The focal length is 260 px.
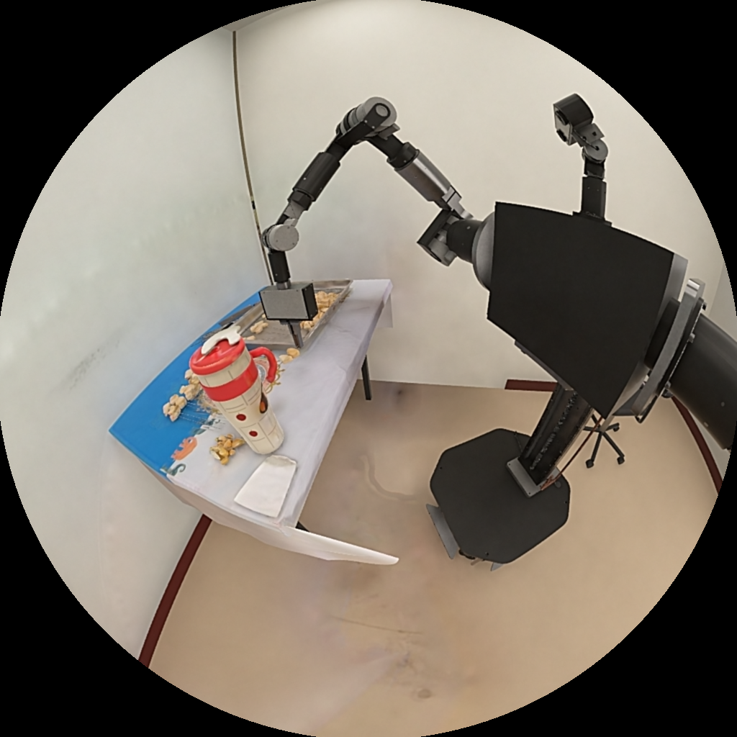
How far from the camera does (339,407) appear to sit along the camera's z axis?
0.623 metres

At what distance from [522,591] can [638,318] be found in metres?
1.160

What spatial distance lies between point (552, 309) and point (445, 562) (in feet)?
3.505

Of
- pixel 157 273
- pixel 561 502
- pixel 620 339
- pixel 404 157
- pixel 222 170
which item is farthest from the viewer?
pixel 222 170

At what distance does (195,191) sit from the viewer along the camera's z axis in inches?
31.91

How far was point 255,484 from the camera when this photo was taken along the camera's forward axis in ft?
1.402

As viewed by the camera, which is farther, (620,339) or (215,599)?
(215,599)

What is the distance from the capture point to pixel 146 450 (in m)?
0.500

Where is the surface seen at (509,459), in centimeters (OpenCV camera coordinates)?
(56.6, 36.6, 88.1)

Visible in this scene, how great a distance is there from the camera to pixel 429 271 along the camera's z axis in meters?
1.298

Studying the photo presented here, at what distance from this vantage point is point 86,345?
1.576 feet

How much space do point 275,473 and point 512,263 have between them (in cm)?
59.1

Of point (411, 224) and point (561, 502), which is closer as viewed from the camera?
point (561, 502)

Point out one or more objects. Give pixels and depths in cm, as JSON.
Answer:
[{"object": "white flat trapezoid", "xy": [275, 473], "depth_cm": 44.7}]

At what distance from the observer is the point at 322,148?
3.184 feet

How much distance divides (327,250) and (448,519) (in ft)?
4.678

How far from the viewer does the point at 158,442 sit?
20.62 inches

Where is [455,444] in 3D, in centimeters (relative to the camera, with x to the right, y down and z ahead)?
(49.1, 43.0, 135.3)
